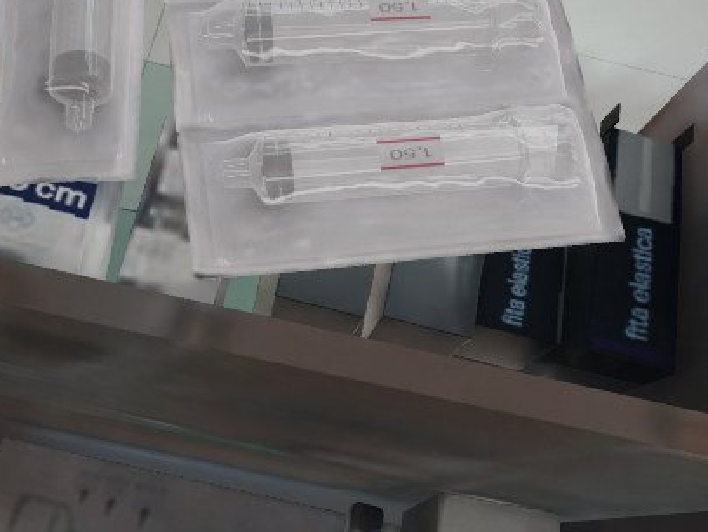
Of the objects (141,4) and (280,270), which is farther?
(141,4)

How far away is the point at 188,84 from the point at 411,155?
8.2 centimetres

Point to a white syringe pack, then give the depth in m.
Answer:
(79,91), 0.226 m

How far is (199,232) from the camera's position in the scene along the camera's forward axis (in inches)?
9.41

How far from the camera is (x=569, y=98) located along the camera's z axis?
0.278 m

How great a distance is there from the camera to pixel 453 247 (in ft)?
0.822

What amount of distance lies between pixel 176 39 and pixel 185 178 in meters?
0.053

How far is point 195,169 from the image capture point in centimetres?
24.6

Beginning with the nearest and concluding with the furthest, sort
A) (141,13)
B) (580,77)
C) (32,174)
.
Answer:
(32,174) → (141,13) → (580,77)

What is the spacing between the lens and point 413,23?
25.0cm

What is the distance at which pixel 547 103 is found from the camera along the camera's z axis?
0.276 meters

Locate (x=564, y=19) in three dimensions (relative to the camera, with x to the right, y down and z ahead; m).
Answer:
(0.080, -0.093, 0.290)

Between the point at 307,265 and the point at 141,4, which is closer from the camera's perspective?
the point at 307,265

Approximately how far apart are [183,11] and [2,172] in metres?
0.083

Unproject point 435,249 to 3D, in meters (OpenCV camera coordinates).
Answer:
(0.027, -0.005, 0.249)

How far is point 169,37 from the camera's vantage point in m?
0.261

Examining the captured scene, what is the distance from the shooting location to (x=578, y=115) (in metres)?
0.276
